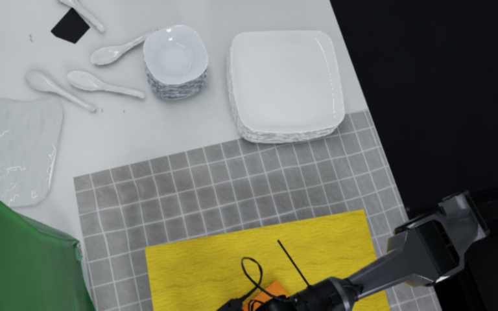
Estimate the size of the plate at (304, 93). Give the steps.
Physical size ≈ 23.9 cm
Endpoints: (232, 84), (340, 77)
Apparent size = √((340 − 232)² + (84 − 77)²) = 108 px
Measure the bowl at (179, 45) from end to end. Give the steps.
Physical size ≈ 12.7 cm
Endpoints: (146, 64), (204, 45)
Apparent size = √((204 − 146)² + (64 − 45)²) = 61 px
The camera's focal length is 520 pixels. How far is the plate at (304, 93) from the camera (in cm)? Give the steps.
Depth = focal length × physical size / apparent size = 520 × 23.9 / 108 = 115.1 cm
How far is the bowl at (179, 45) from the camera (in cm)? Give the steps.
Depth = focal length × physical size / apparent size = 520 × 12.7 / 61 = 108.3 cm
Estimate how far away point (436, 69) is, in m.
2.182
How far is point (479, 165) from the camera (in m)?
2.075
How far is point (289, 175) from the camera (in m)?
1.130
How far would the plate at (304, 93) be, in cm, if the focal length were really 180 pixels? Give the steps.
Depth = focal length × physical size / apparent size = 180 × 23.9 / 108 = 39.8 cm
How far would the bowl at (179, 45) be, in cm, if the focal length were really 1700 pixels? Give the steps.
Depth = focal length × physical size / apparent size = 1700 × 12.7 / 61 = 353.9 cm
